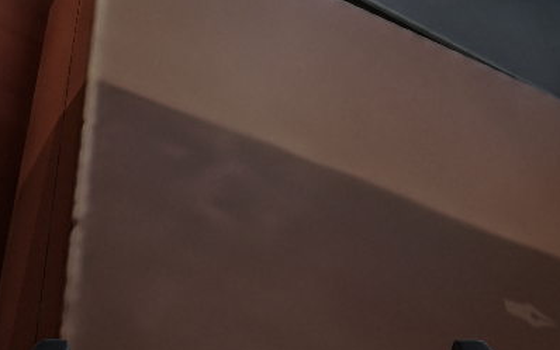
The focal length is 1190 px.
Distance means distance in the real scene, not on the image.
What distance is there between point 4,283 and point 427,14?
191 millimetres

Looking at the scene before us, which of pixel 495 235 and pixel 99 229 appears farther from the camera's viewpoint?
pixel 495 235

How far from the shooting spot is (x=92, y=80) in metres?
0.258

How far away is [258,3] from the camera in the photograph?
12.48 inches

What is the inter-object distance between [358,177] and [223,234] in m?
0.052

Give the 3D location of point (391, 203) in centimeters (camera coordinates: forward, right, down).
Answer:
(28.7, 2.7, 0.7)

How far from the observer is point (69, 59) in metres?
0.278

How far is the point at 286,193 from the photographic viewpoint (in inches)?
10.52

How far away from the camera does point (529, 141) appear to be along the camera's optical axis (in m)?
0.343

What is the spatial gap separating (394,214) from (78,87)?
0.081m

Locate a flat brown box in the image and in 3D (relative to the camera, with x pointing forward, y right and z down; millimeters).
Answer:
[13, 316], at (235, -53, 28)

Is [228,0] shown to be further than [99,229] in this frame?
Yes

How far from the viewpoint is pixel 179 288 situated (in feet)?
0.750

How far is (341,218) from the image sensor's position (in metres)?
0.272

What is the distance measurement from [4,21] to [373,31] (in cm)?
10.4

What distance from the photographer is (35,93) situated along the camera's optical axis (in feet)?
1.017

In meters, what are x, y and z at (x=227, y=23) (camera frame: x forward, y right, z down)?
(0.303, -0.013, -0.039)
